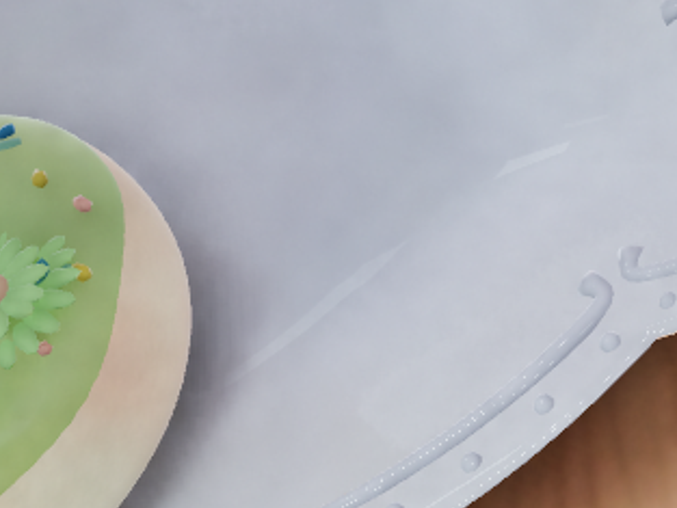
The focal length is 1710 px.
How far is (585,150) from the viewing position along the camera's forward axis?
206 millimetres

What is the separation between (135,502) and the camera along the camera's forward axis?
21.1cm

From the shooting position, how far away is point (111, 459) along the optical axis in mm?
199

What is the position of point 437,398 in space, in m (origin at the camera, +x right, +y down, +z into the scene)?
(0.011, 0.016, 0.194)

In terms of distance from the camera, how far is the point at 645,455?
0.674ft

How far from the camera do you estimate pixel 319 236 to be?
8.88 inches

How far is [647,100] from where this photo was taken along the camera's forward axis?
0.662ft

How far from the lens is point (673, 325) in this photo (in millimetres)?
182

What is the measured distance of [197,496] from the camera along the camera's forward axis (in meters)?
0.206

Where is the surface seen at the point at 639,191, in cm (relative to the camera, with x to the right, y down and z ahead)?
(3.5, -0.7, 19.6)

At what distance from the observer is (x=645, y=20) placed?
0.674 ft

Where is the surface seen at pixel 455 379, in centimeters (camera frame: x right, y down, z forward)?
(1.3, 1.4, 19.5)
